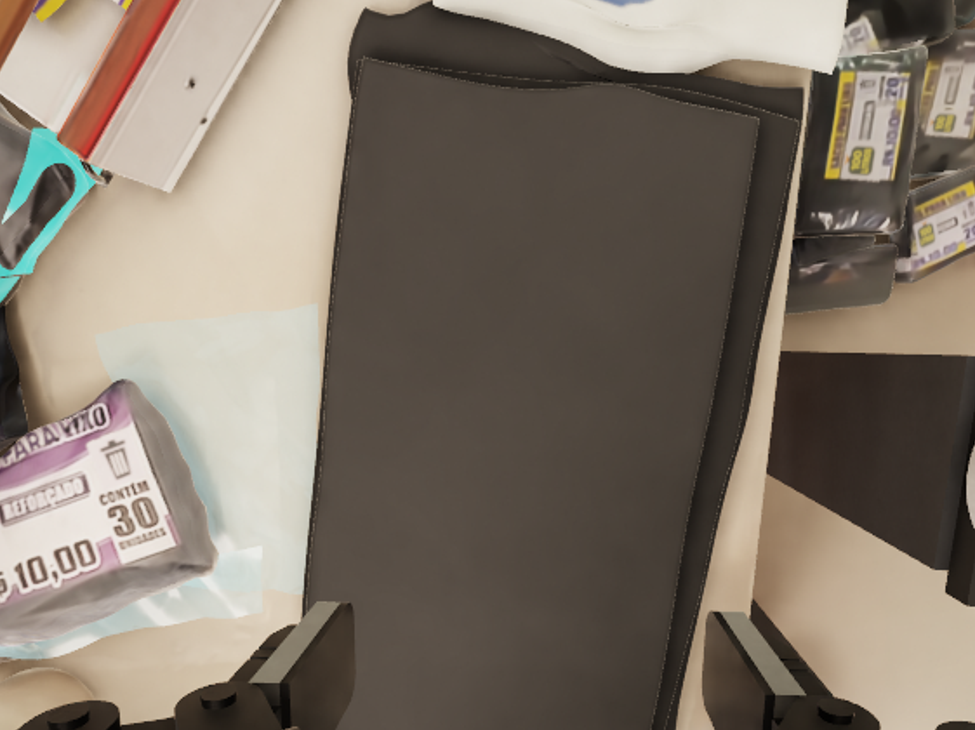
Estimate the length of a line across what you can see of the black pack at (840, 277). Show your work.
True size ≈ 8.4 cm
Endpoints: (838, 255), (844, 307)
Size in the image = √((844 - 838)² + (307 - 255)²) = 52 px
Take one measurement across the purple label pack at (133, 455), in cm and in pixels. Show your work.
True size ≈ 19.1 cm
Endpoints: (107, 332), (170, 624)
Size in the image = √((170 - 107)² + (624 - 332)²) = 299 px
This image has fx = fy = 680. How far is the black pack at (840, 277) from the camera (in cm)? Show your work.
Distance = focal length × true size / size in the image = 680 × 8.4 / 52 = 109.8 cm
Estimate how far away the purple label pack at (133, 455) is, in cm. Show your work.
Distance = focal length × true size / size in the image = 680 × 19.1 / 299 = 43.4 cm
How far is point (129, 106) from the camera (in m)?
0.351
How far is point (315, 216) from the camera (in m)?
0.416
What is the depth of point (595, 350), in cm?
40.0
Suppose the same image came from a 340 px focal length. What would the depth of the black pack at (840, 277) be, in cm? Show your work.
Distance = focal length × true size / size in the image = 340 × 8.4 / 52 = 54.9 cm
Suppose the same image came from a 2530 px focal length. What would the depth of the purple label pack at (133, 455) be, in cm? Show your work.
Distance = focal length × true size / size in the image = 2530 × 19.1 / 299 = 161.6 cm
